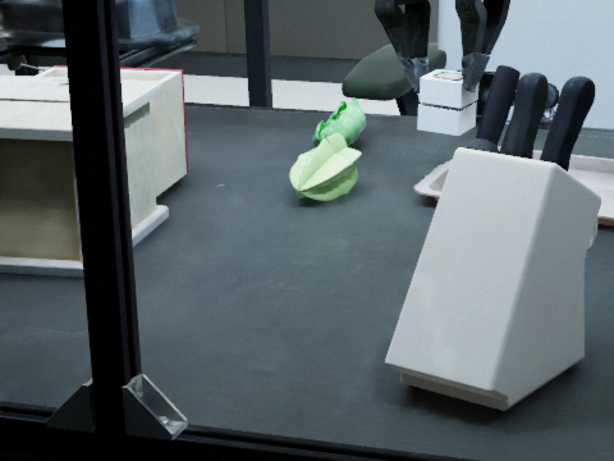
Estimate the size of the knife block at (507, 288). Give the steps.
True span: about 14.4 cm
Edge pixels: (470, 402), (550, 162)
Span in the image = sqrt((550 - 470)^2 + (402 - 162)^2) = 253 px
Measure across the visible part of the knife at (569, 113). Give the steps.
True span: about 5.4 cm
Edge pixels: (552, 162), (584, 76)
Span in the image = sqrt((584 - 552)^2 + (162 - 76)^2) = 92 px
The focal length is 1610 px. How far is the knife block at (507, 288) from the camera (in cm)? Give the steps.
Depth = focal length * true span / span in the image = 1610 * 14.4 / 253 = 91.6 cm
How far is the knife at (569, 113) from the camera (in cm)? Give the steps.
Depth = focal length * true span / span in the image = 1610 * 5.4 / 92 = 94.5 cm
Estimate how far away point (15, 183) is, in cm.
114.6
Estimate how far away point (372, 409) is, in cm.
93.1
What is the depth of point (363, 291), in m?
1.114
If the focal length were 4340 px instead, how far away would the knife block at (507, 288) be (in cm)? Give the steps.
Depth = focal length * true span / span in the image = 4340 * 14.4 / 253 = 247.0 cm
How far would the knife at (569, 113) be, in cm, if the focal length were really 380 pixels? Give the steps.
Depth = focal length * true span / span in the image = 380 * 5.4 / 92 = 22.3 cm
